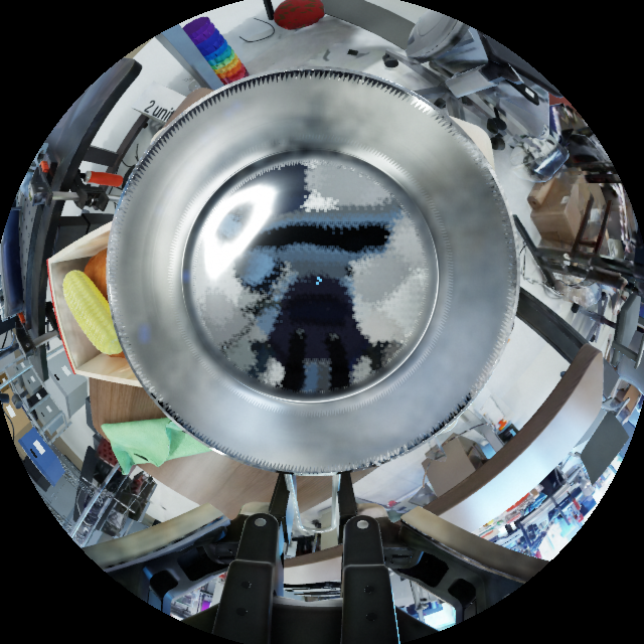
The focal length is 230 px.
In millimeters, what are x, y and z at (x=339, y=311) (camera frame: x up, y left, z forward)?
(4, -6, 78)

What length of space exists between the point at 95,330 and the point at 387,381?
190 millimetres

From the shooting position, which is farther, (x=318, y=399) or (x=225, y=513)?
(x=225, y=513)

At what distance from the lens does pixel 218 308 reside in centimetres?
7.8

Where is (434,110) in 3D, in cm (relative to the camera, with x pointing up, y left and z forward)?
(5.9, -3.1, 3.8)

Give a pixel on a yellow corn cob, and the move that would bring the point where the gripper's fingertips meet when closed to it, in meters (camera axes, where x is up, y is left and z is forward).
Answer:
(98, 326), offset (0.081, 0.155, 0.007)

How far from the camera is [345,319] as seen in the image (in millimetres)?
79

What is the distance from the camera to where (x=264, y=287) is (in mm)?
76

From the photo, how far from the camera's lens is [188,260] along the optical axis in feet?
0.24

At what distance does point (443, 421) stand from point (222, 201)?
0.11m

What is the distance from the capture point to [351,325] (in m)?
0.08

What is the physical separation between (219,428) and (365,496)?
1.89 meters

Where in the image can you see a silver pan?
(232, 249)

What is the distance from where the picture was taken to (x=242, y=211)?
0.224 ft

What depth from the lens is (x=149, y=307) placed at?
0.07 meters

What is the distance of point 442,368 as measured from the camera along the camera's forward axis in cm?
7.4

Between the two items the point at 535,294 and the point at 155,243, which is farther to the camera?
the point at 535,294

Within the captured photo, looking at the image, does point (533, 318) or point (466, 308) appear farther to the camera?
point (533, 318)

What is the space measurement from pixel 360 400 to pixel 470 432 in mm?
1610
